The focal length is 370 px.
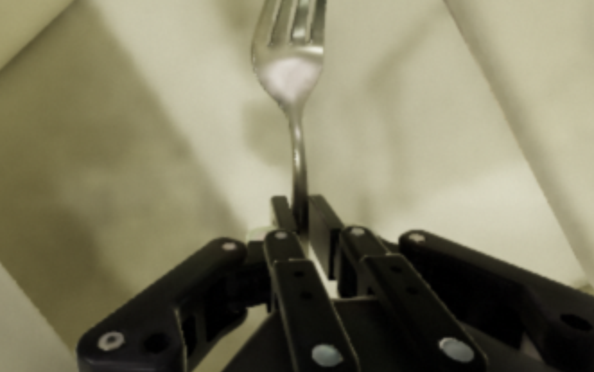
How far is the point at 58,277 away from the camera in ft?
0.896

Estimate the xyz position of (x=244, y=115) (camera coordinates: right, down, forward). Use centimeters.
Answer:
(-3.1, -4.1, 21.0)

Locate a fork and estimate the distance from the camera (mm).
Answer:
(273,62), 142 mm

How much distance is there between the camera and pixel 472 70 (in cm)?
19.1

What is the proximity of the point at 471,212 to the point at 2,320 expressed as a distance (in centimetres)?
21.6

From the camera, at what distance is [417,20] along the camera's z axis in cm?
18.4

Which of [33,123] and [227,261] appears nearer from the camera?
[227,261]

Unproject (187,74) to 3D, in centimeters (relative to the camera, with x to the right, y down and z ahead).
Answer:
(-6.4, -6.5, 20.4)

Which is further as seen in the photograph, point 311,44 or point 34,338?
point 311,44

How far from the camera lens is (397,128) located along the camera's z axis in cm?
20.5

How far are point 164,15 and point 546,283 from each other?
20.1 centimetres

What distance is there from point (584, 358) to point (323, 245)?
78mm

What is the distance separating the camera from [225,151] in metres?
0.220

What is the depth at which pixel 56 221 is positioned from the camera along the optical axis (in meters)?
0.253

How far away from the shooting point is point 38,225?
257 mm

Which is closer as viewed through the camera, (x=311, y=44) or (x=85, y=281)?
(x=311, y=44)

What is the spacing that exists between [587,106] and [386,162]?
92mm

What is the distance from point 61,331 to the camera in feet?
0.966
